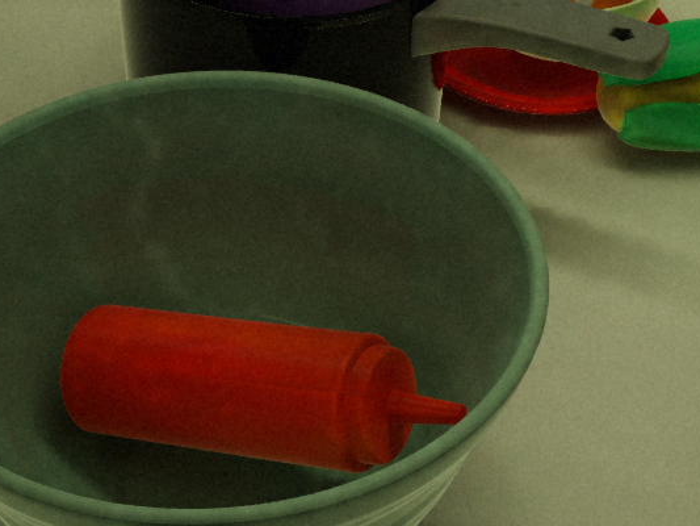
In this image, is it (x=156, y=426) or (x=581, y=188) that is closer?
(x=156, y=426)

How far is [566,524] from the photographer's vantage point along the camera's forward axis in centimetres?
48.9

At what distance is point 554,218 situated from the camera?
23.21 inches

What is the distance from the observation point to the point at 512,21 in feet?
1.78

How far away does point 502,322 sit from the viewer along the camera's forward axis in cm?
44.7

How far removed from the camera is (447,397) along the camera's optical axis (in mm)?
473

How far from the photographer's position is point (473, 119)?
0.63 m

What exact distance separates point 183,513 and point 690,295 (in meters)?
0.24

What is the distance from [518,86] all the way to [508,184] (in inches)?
7.38

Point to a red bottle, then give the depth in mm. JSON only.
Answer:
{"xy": [343, 375], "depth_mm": 435}

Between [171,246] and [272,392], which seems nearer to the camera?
[272,392]

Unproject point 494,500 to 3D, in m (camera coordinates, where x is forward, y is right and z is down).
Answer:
(0.495, 0.041, 0.067)

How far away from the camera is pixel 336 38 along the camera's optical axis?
0.54 metres

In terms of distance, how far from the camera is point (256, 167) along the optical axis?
0.51m

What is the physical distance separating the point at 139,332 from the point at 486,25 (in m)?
0.15

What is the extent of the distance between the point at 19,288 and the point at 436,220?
11.7 centimetres

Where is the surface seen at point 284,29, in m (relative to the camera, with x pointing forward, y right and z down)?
(0.530, -0.020, -0.070)

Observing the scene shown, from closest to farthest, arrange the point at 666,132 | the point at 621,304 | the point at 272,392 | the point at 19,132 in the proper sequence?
the point at 272,392 → the point at 19,132 → the point at 621,304 → the point at 666,132
